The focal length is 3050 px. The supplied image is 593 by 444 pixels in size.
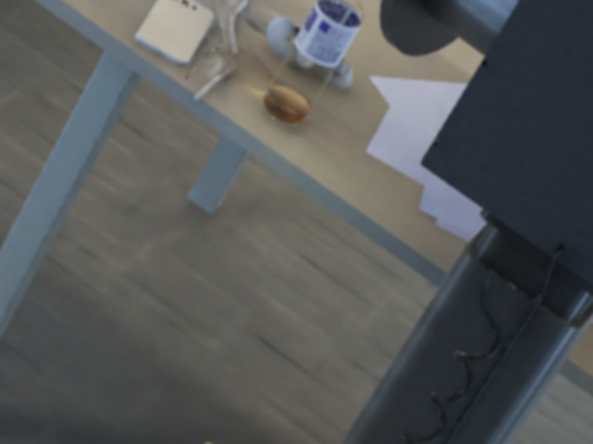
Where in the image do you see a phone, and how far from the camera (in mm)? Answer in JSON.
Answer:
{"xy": [181, 25], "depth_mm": 3955}

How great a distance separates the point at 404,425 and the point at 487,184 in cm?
32.0

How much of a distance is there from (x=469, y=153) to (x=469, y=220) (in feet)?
2.330

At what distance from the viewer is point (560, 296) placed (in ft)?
10.662

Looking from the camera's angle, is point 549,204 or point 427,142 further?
point 427,142

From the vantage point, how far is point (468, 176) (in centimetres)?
322.1

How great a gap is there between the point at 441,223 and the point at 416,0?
70.9 centimetres

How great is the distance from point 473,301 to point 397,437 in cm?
20.0

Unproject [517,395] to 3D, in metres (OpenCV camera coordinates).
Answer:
(0.239, 0.187, 3.304)

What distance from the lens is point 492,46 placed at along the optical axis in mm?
3155

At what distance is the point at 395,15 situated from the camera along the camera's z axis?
10.504 ft

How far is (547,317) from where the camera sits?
10.678 feet

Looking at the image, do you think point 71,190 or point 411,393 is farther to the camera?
point 71,190

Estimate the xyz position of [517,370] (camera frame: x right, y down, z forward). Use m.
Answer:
(0.238, 0.160, 3.293)

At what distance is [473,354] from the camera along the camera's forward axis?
330.8 centimetres

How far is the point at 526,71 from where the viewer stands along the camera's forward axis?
10.335ft

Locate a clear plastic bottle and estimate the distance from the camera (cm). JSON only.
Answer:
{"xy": [326, 18], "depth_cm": 380.8}

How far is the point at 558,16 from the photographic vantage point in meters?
3.114

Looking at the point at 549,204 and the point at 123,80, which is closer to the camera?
the point at 549,204
